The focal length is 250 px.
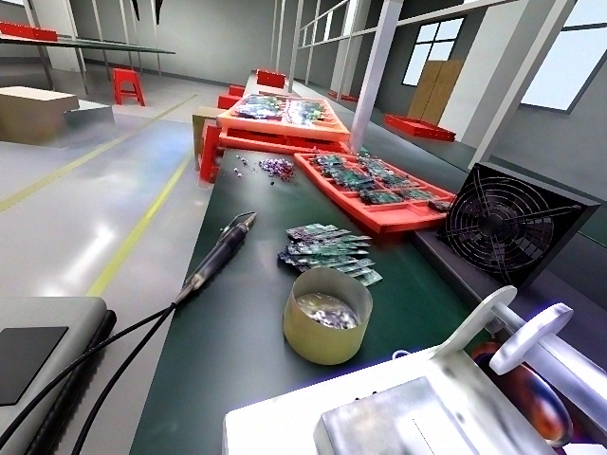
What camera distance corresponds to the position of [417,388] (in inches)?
5.21

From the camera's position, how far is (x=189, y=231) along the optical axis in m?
1.527

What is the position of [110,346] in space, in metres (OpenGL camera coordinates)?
(-0.683, -0.421, -0.897)

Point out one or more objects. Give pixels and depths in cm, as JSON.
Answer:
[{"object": "soldering iron", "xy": [230, 241], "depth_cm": 32.1}, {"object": "yellow container", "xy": [315, 342], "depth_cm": 21.5}, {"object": "black fan", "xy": [513, 205], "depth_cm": 32.4}, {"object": "circuit board", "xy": [320, 228], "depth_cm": 41.1}]

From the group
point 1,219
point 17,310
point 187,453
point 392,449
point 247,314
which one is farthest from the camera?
point 1,219

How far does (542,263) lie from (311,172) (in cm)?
43.8

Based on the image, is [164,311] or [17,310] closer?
[164,311]

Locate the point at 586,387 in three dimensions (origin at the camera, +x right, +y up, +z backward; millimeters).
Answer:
(134, -76, -120)

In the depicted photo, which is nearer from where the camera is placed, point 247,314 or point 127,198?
point 247,314

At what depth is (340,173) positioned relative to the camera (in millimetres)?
582

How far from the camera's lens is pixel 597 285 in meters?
0.430

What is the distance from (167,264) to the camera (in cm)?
127.0

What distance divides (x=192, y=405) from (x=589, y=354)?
382 millimetres

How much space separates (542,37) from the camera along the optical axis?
761 millimetres

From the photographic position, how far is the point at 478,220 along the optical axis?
0.351 meters

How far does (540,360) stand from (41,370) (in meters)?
0.962

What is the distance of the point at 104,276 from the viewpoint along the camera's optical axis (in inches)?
45.15

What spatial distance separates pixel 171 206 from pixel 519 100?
186.9 centimetres
